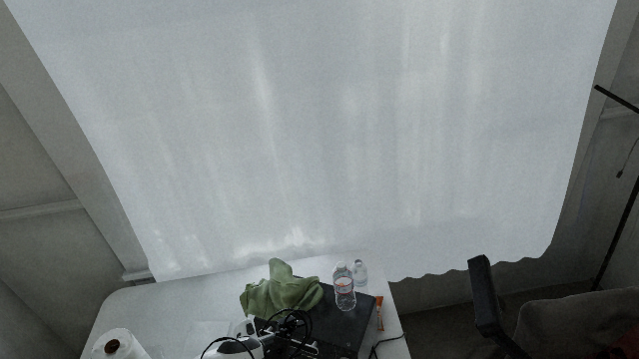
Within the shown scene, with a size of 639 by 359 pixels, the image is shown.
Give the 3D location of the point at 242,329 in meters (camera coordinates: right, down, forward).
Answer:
(-0.201, 0.390, 0.986)

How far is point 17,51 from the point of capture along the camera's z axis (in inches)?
42.95

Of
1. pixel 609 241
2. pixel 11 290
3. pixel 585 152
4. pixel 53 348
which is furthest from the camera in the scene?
pixel 609 241

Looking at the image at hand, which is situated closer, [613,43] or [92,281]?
[613,43]

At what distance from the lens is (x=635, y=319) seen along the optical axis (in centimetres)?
138.3

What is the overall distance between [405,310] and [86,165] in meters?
1.776

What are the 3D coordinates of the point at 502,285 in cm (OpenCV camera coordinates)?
(104.8, 60.8, 217.3)

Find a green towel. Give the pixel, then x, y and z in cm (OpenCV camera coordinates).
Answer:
[289,287], at (-9.4, 33.5, 117.3)

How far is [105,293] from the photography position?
1.799 m

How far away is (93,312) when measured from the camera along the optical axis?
1.870 meters

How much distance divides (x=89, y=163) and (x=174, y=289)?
2.058ft

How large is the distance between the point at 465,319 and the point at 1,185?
2.257 metres

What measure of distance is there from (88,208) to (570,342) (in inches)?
73.29

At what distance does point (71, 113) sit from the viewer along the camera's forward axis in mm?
1221

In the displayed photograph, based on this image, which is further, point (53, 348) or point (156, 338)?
point (53, 348)

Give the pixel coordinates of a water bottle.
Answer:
(342, 295)

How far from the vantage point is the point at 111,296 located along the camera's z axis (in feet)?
5.338

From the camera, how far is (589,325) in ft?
4.567

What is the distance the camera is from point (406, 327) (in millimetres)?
2144
